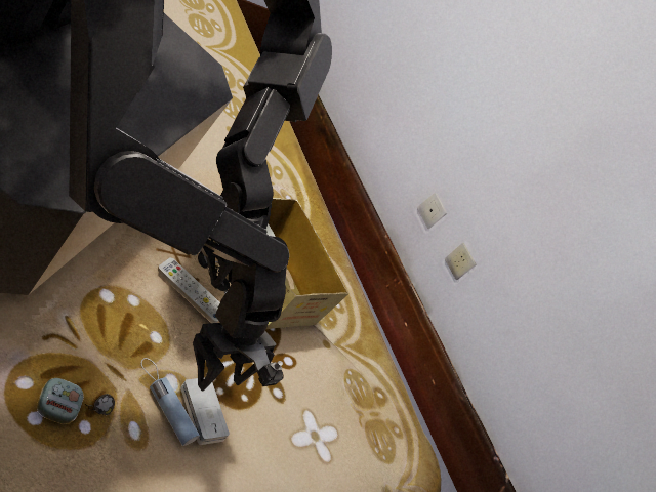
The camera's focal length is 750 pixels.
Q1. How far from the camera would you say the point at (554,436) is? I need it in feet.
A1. 7.0

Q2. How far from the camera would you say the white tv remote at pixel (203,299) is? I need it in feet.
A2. 4.5

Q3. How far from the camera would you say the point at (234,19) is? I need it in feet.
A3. 6.9

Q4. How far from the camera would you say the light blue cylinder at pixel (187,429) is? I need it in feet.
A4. 3.9

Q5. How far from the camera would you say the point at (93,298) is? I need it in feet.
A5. 4.1

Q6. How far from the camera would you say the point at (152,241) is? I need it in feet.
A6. 4.6

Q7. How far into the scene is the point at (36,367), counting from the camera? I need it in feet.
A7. 3.6

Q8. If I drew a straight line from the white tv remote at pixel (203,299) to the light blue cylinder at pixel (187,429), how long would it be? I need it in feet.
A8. 0.9

